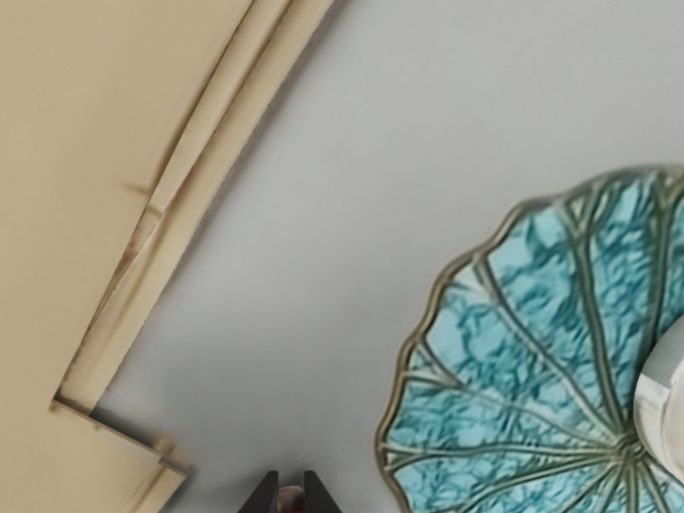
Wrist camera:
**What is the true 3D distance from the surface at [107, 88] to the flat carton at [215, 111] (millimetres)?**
Around 25 millimetres.

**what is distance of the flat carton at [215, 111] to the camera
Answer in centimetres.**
Around 10.7 centimetres.

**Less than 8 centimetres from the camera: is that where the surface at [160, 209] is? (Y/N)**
N.

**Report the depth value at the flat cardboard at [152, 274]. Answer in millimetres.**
Around 113 millimetres.

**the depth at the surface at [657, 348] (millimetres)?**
Around 135 millimetres.

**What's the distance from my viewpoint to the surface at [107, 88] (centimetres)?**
Around 10.1 centimetres.

